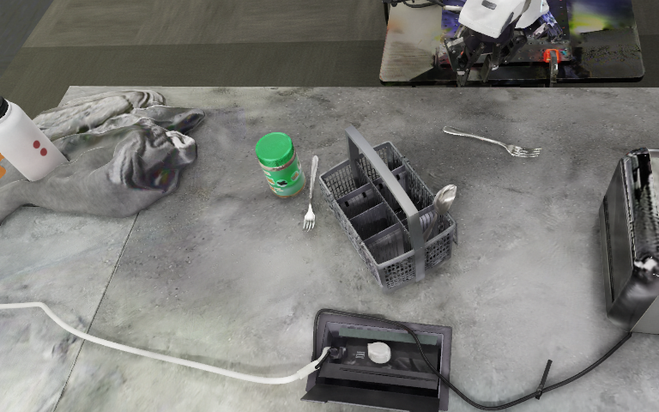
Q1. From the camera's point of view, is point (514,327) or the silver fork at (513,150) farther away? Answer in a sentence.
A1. The silver fork at (513,150) is the farther one.

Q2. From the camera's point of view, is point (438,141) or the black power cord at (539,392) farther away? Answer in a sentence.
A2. Point (438,141) is the farther one.

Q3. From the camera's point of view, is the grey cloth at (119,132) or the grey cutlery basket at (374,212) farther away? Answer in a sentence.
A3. The grey cloth is the farther one.

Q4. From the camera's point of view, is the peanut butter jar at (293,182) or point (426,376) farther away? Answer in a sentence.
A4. The peanut butter jar at (293,182) is the farther one.

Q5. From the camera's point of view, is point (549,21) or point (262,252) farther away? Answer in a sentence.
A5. Point (549,21) is the farther one.

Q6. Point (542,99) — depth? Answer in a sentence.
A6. The depth is 1151 millimetres.

